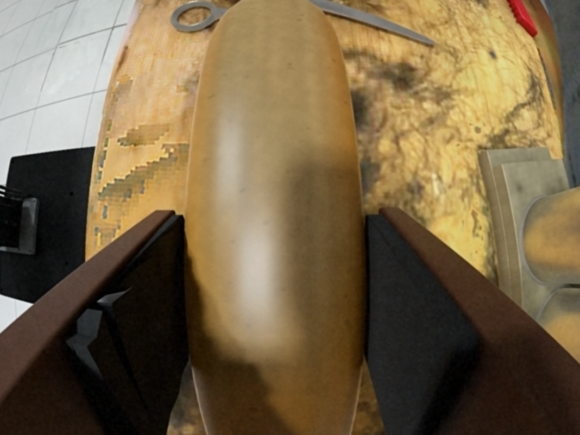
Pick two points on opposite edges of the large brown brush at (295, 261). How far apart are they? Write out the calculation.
True size ≈ 3.1 cm
Endpoints: (184, 261), (365, 261)
Apparent size = 365 − 184 = 181 px
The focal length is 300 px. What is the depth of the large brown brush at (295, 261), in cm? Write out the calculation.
Distance = focal length × true size / apparent size = 300 × 3.1 / 181 = 5.1 cm
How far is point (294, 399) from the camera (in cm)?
4.3
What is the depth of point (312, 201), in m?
0.05
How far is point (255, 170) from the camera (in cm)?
4.8
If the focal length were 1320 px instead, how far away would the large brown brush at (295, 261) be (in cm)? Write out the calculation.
Distance = focal length × true size / apparent size = 1320 × 3.1 / 181 = 22.6 cm
